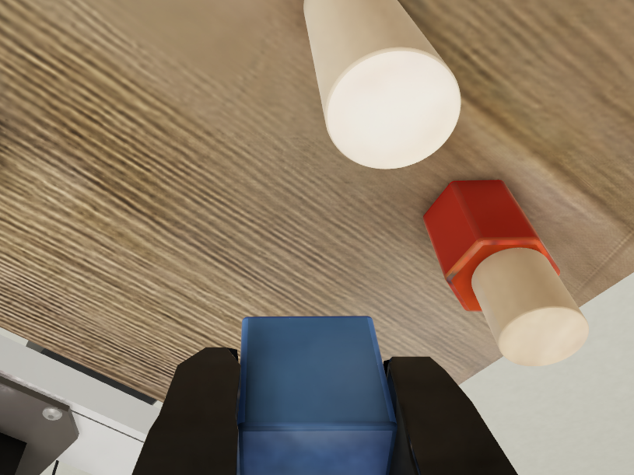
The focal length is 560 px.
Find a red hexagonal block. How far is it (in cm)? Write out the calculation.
Pixel: (496, 214)
Edges: (441, 268), (525, 215)
Apparent size = √((525 − 441)² + (268 − 215)²) = 99 px
Physical size ≈ 3.7 cm
Distance = focal length × physical size / apparent size = 560 × 3.7 / 99 = 20.9 cm
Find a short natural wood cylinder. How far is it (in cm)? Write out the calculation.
Pixel: (542, 330)
Edges: (489, 326), (566, 287)
Apparent size = √((566 − 489)² + (326 − 287)²) = 86 px
Physical size ≈ 2.8 cm
Distance = focal length × physical size / apparent size = 560 × 2.8 / 86 = 18.2 cm
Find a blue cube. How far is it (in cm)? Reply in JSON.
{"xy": [324, 460], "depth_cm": 10.7}
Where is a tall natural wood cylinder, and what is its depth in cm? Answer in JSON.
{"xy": [395, 120], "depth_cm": 12.3}
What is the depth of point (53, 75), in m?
0.21
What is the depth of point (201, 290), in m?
0.27
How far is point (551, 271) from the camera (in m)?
0.20
